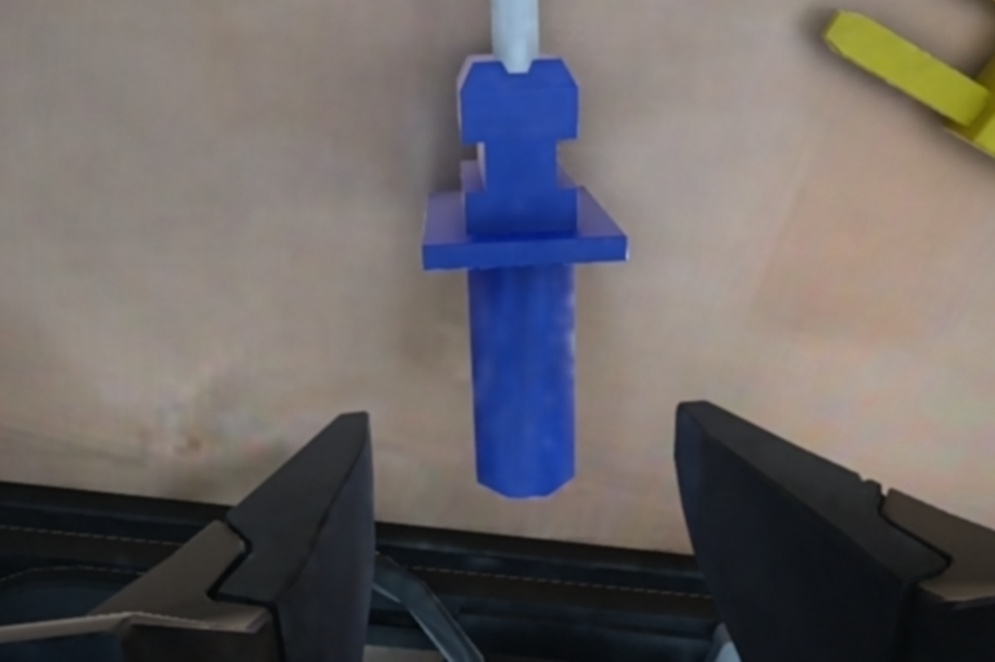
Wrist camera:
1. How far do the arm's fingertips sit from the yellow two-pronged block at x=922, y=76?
about 94 millimetres
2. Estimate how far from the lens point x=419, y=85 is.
about 138 millimetres
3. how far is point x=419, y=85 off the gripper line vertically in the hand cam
47 millimetres up
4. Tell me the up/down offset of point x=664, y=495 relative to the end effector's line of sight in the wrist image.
52 millimetres down
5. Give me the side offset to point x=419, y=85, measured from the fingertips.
15 millimetres left
